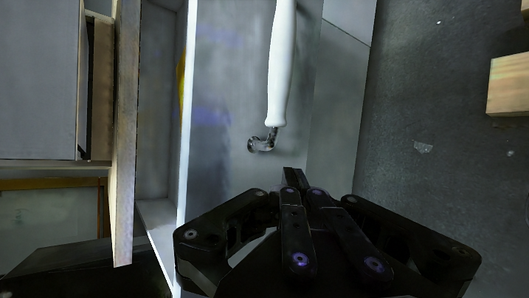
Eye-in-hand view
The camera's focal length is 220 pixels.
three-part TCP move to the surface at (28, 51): left 10.4 inches, up 4.0 inches, forward 3.0 inches
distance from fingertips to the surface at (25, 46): 11.7 inches
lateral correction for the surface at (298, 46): right 0.4 inches
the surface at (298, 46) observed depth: 7.8 inches
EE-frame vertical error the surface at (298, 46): up 4.1 inches
